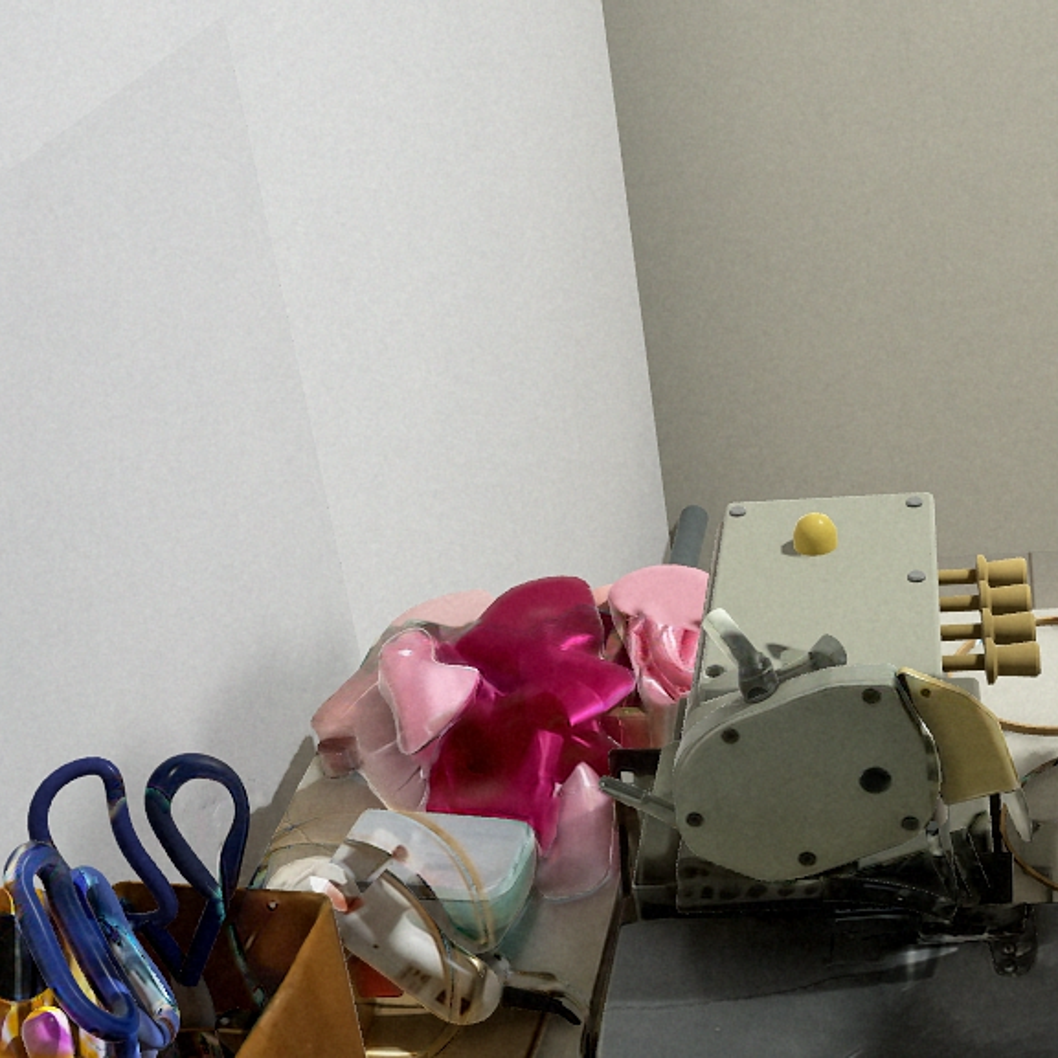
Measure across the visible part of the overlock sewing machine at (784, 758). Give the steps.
Actual size ≈ 14.3 cm
Endpoints: (609, 795), (927, 728)
Apparent size = √((927 - 609)² + (795 - 728)²) = 325 px
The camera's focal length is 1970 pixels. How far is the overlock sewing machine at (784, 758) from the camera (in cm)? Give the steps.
Distance = focal length · actual size / apparent size = 1970 · 14.3 / 325 = 86.7 cm
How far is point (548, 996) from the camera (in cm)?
99.4
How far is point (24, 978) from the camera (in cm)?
81.2
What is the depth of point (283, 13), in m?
1.430
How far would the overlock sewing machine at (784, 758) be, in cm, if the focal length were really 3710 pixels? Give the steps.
Distance = focal length · actual size / apparent size = 3710 · 14.3 / 325 = 163.2 cm
